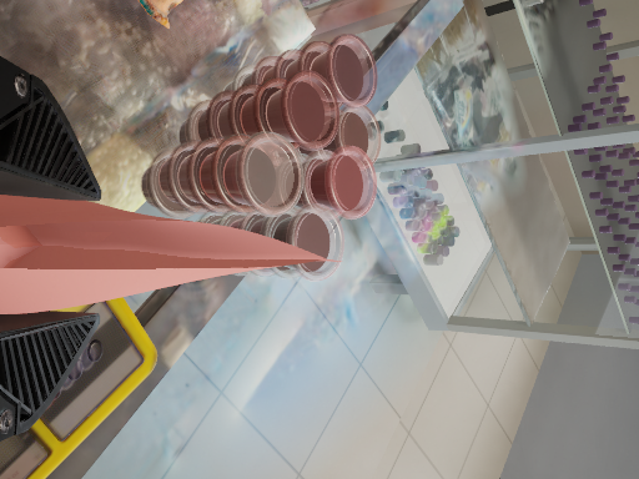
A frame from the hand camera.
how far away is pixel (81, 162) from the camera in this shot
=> 0.178 m
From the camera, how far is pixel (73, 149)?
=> 0.172 m
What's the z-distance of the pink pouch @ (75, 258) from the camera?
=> 0.245 m
